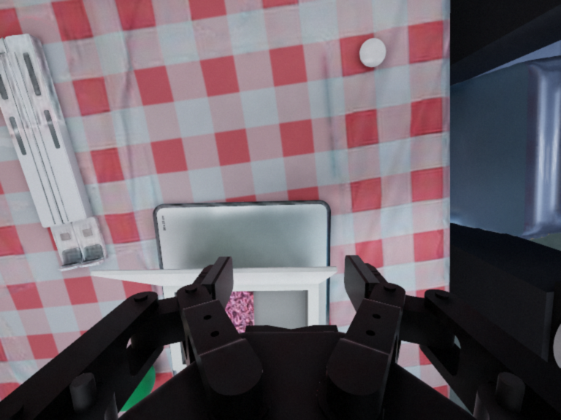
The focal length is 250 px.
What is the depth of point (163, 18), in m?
0.287
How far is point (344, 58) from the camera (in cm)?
29.3
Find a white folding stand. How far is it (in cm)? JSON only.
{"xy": [24, 122], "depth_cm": 29.7}
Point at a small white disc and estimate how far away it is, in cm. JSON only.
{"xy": [375, 49], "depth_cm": 28.1}
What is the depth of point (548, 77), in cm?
33.6
